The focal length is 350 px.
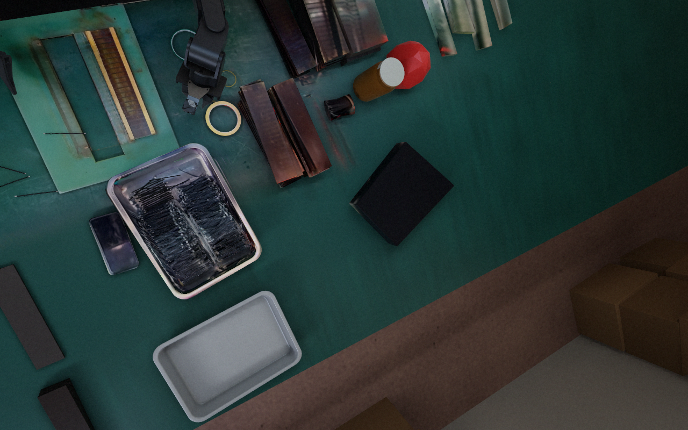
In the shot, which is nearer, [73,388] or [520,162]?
[73,388]

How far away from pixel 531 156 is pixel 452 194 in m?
0.420

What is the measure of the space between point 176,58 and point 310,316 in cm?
85.6

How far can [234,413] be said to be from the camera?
6.183ft

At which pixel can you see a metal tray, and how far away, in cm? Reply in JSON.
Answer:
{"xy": [190, 169], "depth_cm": 98.6}

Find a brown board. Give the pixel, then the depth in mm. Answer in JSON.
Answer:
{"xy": [274, 154], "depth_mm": 985}

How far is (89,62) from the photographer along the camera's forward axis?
87.3 cm

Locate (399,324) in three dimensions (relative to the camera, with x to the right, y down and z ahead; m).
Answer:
(0.346, 0.686, 2.221)

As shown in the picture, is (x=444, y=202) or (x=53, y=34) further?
(x=444, y=202)

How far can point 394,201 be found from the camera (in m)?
1.174

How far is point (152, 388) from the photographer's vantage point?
1.009m

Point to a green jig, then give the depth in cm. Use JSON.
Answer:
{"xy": [73, 161], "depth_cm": 88.1}

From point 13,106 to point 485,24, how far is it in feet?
4.710

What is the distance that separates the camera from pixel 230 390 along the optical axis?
1.080m

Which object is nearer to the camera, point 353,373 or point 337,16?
point 337,16

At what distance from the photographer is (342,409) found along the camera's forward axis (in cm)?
213.0

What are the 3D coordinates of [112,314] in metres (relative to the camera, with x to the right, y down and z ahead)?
(-0.624, 0.268, 0.952)

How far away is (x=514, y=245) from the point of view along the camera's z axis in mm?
1478

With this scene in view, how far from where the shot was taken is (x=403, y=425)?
1.989 metres

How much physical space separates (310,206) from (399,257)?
383 mm
